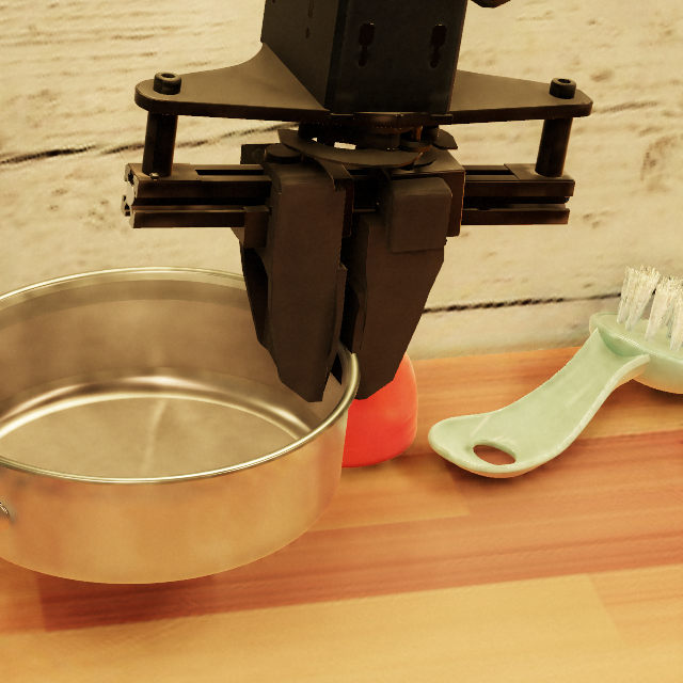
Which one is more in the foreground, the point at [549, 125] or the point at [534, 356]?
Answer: Of the two, the point at [549, 125] and the point at [534, 356], the one nearest the camera is the point at [549, 125].
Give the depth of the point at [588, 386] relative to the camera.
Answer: In this image, the depth of the point at [588, 386] is roughly 24.1 in.
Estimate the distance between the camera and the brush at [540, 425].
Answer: In this image, the depth of the brush at [540, 425] is roughly 24.0 in.
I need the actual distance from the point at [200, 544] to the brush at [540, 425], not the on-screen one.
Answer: The direct distance between the point at [200, 544] and the brush at [540, 425] works out to 5.5 in.
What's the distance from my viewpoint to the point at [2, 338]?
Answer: The range from the camera to the point at [2, 338] is 21.9 in.
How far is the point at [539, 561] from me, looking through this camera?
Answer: The camera depth at the point at [539, 561] is 22.2 in.
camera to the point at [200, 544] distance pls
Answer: From where the picture was taken, the point at [200, 544] is about 19.5 in away.
